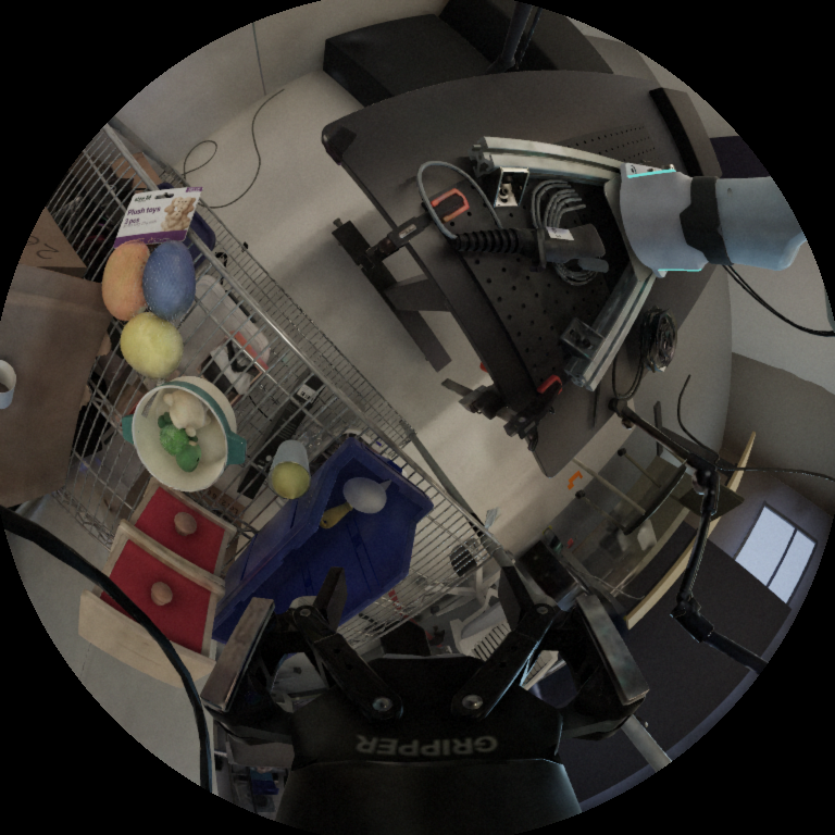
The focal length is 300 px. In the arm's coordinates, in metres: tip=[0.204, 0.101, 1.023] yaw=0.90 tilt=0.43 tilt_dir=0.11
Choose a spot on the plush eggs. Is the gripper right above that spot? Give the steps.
Plush eggs: pixel (146, 337)
Spot straight below the gripper: (335, 346)
Offset right in the image ≈ -0.227 m
Offset up in the image ≈ 0.143 m
Image right, in the arm's axes = (cos(yaw), sin(yaw)) = (cos(0.90), sin(0.90)) = (0.622, 0.783)
Image up, in the arm's axes = (-sin(yaw), cos(yaw)) = (-0.783, 0.622)
Move = offset right × image right + offset up × image up = -0.227 × (0.622, 0.783) + 0.143 × (-0.783, 0.622) = (-0.253, -0.089) m
Goal = tip + move = (0.204, 0.101) + (-0.253, -0.089) = (-0.049, 0.012) m
Distance to move = √((-0.253)² + (-0.089)²) = 0.268 m
Lined up (within 0.02 m)? 0.268 ≥ 0.02, so no
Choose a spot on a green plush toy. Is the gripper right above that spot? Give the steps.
Green plush toy: pixel (188, 453)
Spot straight below the gripper: (335, 346)
Offset right in the image ≈ -0.222 m
Offset up in the image ≈ 0.000 m
Image right, in the arm's axes = (cos(yaw), sin(yaw)) = (cos(0.90), sin(0.90)) = (0.622, 0.783)
Image up, in the arm's axes = (-sin(yaw), cos(yaw)) = (-0.783, 0.622)
Move = offset right × image right + offset up × image up = -0.222 × (0.622, 0.783) + 0.000 × (-0.783, 0.622) = (-0.138, -0.174) m
Goal = tip + move = (0.204, 0.101) + (-0.138, -0.174) = (0.066, -0.073) m
Distance to move = √((-0.138)² + (-0.174)²) = 0.222 m
Lined up (within 0.02 m)? 0.222 ≥ 0.02, so no
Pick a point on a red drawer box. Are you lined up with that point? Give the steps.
Red drawer box: pixel (178, 518)
Spot straight below the gripper: (335, 346)
Offset right in the image ≈ -0.255 m
Offset up in the image ≈ -0.071 m
Image right, in the arm's axes = (cos(yaw), sin(yaw)) = (cos(0.90), sin(0.90)) = (0.622, 0.783)
Image up, in the arm's axes = (-sin(yaw), cos(yaw)) = (-0.783, 0.622)
Move = offset right × image right + offset up × image up = -0.255 × (0.622, 0.783) + (-0.071) × (-0.783, 0.622) = (-0.103, -0.244) m
Goal = tip + move = (0.204, 0.101) + (-0.103, -0.244) = (0.101, -0.143) m
Distance to move = √((-0.103)² + (-0.244)²) = 0.265 m
Lined up (within 0.02 m)? 0.265 ≥ 0.02, so no
